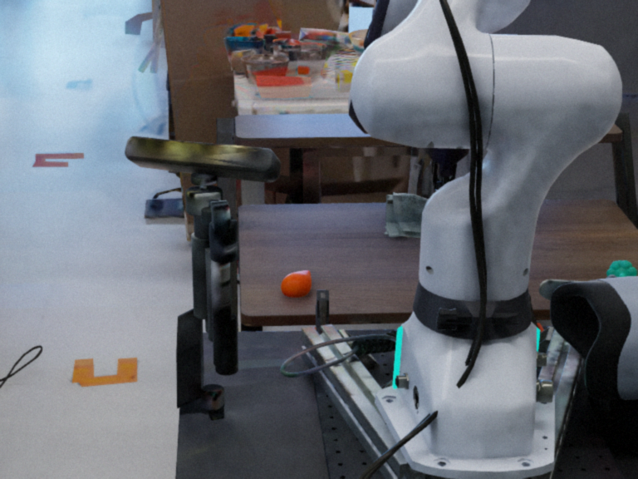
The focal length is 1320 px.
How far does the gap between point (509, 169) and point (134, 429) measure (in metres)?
1.84

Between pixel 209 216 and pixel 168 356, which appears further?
pixel 168 356

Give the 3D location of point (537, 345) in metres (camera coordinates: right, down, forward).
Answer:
(0.225, 0.109, 1.365)

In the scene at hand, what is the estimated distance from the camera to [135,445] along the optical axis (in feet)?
9.35

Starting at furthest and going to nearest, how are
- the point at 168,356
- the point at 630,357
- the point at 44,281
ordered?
the point at 44,281
the point at 168,356
the point at 630,357

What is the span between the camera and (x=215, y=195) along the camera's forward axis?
1438 millimetres

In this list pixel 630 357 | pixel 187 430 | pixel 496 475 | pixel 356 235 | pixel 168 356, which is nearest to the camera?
pixel 496 475

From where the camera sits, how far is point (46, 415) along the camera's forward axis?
2.97 m

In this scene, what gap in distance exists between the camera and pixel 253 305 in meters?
1.80

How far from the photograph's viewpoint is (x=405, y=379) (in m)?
1.34

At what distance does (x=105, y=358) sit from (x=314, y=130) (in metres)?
1.31

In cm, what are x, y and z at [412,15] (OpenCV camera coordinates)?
(8.9, -21.4, 126.4)

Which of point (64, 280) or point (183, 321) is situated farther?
point (64, 280)

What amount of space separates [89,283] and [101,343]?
1.321 ft

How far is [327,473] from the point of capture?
138.3 cm

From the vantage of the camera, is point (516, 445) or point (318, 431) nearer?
point (516, 445)

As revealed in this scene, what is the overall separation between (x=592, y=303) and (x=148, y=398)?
69.71 inches

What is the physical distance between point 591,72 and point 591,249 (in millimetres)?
822

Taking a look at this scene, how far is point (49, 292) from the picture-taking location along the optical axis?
11.893ft

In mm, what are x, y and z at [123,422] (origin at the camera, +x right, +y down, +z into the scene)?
(-436, 408, 2943)

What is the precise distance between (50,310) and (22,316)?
0.247 ft

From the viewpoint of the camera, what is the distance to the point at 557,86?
1.21 m

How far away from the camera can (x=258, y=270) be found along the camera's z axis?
191.7cm
